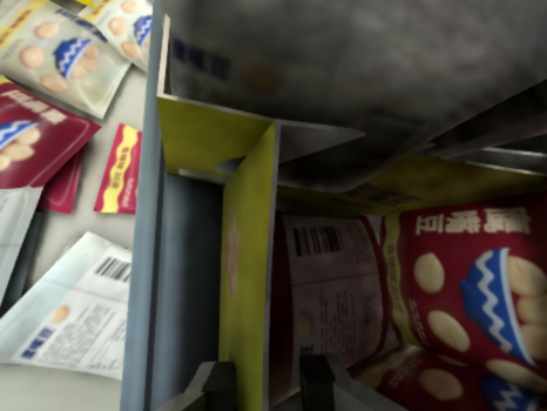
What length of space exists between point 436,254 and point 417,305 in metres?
0.039

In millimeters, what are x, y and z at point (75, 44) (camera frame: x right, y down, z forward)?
(-211, -172, 216)

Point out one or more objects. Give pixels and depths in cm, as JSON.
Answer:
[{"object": "yellow cardboard display box", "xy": [247, 267], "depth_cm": 6.1}, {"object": "cream packet", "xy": [29, 28], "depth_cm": 20.2}]

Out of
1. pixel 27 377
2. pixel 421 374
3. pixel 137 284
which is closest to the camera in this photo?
pixel 137 284

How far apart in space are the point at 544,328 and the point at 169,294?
173 millimetres

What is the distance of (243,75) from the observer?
0.056 m

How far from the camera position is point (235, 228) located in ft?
0.257

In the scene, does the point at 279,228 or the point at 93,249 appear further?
the point at 93,249

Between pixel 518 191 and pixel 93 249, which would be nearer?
pixel 518 191

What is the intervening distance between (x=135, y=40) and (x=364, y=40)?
32.2 centimetres

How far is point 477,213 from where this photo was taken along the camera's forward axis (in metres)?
0.105

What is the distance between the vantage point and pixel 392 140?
57 millimetres

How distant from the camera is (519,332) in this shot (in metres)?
0.086

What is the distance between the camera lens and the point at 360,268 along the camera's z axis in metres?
0.120

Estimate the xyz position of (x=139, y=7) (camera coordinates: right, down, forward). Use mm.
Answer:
(-168, -248, 253)

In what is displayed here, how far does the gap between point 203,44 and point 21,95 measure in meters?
0.243

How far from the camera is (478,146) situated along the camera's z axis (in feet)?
0.198

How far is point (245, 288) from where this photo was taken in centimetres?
6.1
